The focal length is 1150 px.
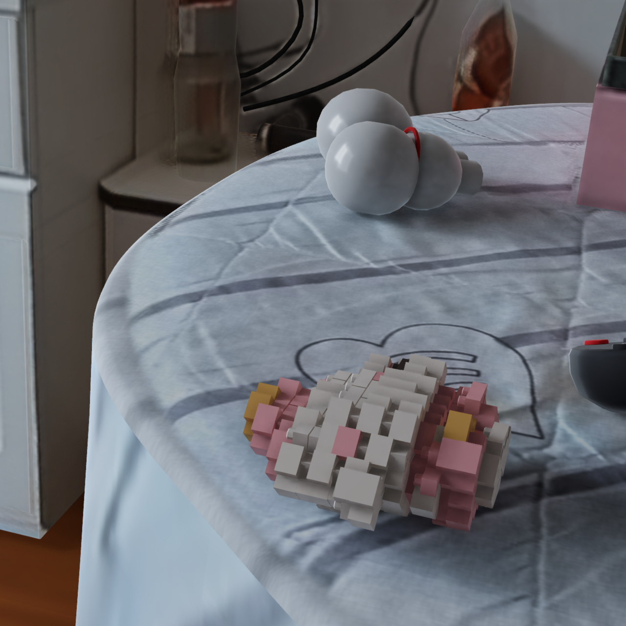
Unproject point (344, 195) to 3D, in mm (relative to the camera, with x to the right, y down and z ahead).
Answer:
(12, -43, 428)

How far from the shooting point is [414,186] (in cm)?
43.2

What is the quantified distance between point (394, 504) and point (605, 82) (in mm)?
271

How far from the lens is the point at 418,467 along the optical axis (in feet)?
0.783

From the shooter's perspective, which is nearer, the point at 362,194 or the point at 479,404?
the point at 479,404

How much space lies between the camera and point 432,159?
43.2 cm

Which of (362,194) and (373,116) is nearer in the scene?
(362,194)

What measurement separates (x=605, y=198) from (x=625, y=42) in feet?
0.777

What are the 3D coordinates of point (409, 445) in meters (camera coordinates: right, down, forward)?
(0.020, 0.027, 0.237)

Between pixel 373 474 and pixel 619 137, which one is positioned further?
pixel 619 137

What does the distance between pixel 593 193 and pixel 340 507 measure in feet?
0.901

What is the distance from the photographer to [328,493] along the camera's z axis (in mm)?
235

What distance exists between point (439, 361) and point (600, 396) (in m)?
0.047

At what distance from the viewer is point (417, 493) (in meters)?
0.236

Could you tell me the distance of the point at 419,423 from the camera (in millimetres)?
242

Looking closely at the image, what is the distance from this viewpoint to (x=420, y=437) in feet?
0.791

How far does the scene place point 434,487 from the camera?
9.21 inches
